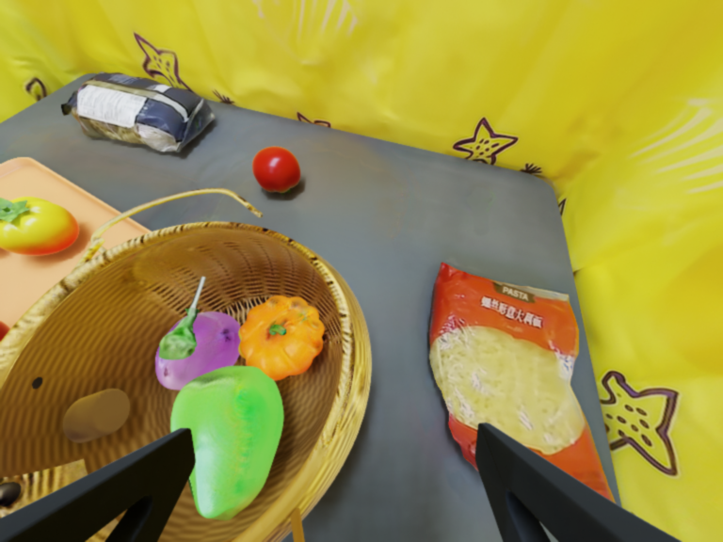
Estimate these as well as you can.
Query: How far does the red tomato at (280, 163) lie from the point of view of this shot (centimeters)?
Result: 33.6 centimeters
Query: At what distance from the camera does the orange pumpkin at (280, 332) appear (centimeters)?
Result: 19.7 centimeters
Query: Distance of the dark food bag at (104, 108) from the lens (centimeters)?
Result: 37.1 centimeters
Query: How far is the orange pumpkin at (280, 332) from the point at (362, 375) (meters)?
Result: 0.083 meters
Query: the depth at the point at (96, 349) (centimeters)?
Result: 19.7 centimeters
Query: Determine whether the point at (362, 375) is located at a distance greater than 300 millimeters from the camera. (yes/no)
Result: no
